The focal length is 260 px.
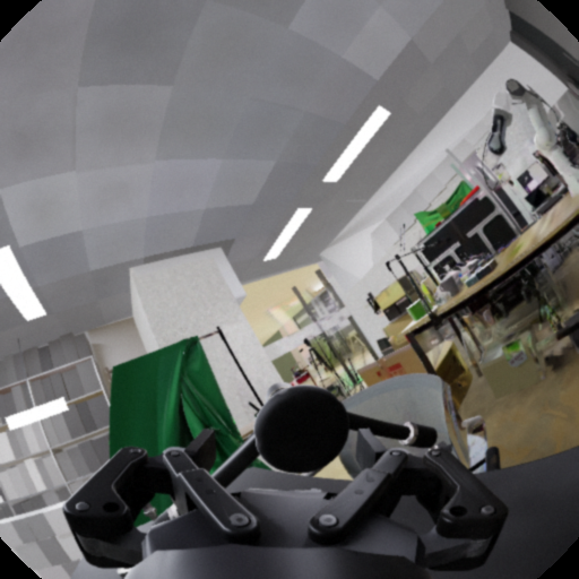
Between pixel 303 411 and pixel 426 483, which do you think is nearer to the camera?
pixel 426 483

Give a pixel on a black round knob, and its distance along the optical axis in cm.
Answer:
[313,428], 16.8 cm

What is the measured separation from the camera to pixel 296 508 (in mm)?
66

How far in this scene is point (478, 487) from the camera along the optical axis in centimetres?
5.5

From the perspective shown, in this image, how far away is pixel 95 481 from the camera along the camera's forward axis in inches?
2.29

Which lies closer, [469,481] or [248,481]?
[469,481]

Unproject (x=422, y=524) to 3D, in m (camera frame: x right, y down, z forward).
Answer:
(0.153, 0.271, 0.188)

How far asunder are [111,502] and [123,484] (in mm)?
19

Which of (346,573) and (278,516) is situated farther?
(278,516)

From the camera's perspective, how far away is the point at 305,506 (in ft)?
0.222

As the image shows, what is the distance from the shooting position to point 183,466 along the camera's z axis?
0.086 metres

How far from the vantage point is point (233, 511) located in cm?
5.7

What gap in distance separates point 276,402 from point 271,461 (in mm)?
47

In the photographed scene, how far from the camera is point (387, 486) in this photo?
0.238ft

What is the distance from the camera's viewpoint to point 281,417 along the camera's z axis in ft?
0.545

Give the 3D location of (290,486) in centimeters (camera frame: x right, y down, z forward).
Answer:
(0.1, 45.9, 49.1)

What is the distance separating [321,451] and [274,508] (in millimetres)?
113

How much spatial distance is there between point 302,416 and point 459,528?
5.27 inches
